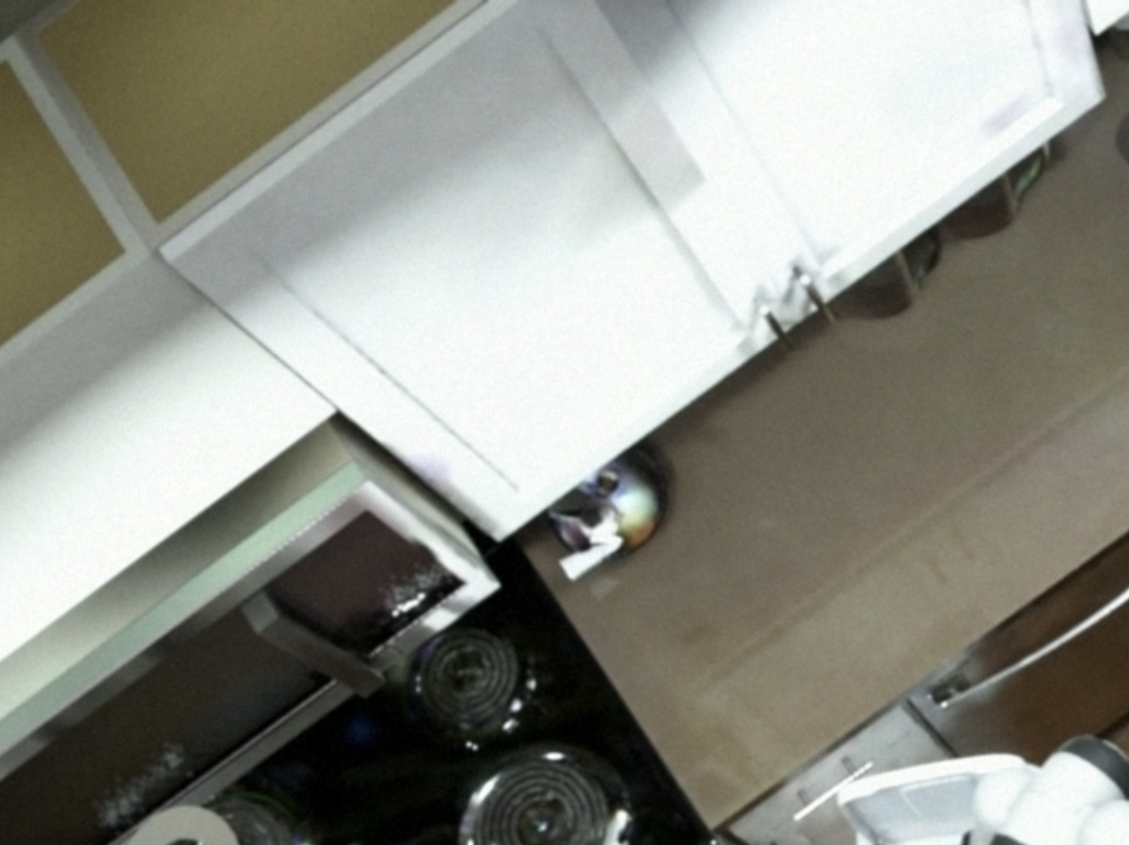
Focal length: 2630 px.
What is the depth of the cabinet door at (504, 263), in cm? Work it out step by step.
True size ~ 45.9 cm
Edge pixels: (314, 386), (686, 146)
Size in pixels = sqrt((686 - 314)**2 + (386 - 146)**2) = 443 px
Distance = focal length * true size / size in pixels = 2630 * 45.9 / 443 = 272.5 cm
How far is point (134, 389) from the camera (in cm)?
257.2
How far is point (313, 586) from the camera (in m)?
2.910
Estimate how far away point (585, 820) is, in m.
3.628
